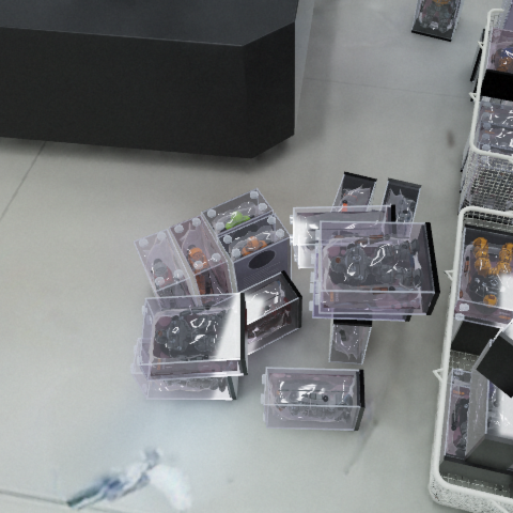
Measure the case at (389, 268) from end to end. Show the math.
Physical size ≈ 11.7 cm
Edge pixels: (318, 268), (437, 268)
Size in the image = 437 - 318 = 119 px
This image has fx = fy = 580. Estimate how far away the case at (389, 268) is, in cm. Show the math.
Distance = focal length · physical size / size in the image = 580 · 11.7 / 119 = 57.0 cm
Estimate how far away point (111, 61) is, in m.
0.786
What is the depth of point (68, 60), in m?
0.791
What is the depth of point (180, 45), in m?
0.755
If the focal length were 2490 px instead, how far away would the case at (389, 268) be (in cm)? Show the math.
Distance = focal length · physical size / size in the image = 2490 · 11.7 / 119 = 244.8 cm
